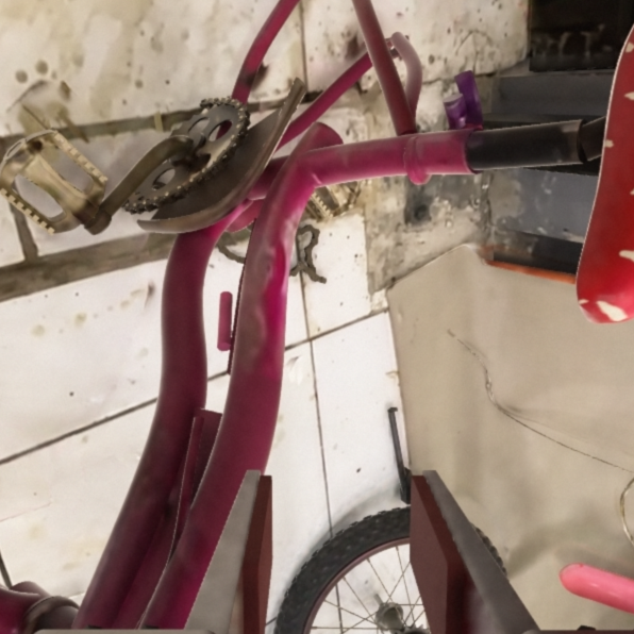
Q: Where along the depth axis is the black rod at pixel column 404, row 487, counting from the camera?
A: 95.7 cm
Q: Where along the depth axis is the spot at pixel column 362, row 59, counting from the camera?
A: 68.7 cm
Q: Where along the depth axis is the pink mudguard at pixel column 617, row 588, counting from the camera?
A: 94.8 cm
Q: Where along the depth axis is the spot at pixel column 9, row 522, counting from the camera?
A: 61.4 cm
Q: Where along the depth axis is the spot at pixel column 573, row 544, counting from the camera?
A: 107.1 cm
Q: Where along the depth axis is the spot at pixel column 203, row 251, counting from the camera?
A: 53.4 cm
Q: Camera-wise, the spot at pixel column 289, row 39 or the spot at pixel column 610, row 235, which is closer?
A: the spot at pixel column 610, row 235
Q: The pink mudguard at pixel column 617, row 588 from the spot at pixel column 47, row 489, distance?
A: 83.7 cm
